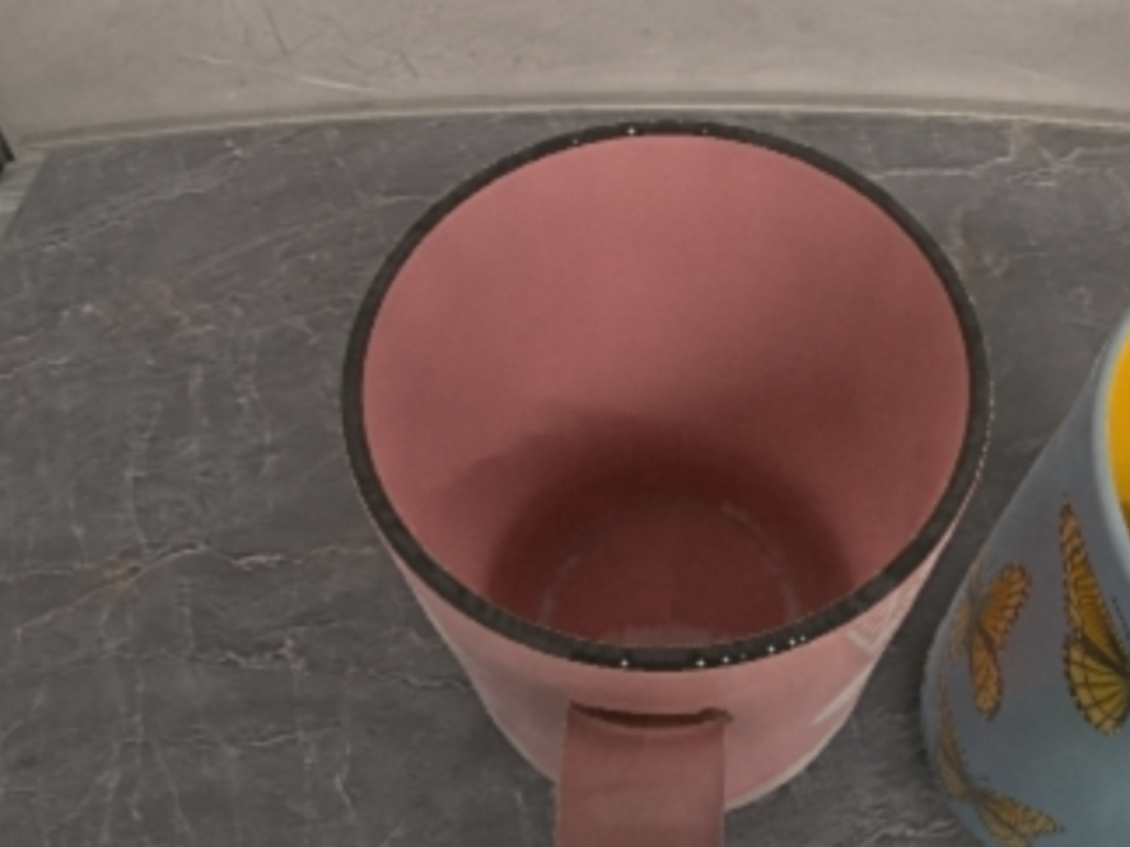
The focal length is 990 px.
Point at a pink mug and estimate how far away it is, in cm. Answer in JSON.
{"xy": [575, 495], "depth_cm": 22.7}
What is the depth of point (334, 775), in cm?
20.7
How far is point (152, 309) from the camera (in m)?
0.28
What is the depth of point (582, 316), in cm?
18.4
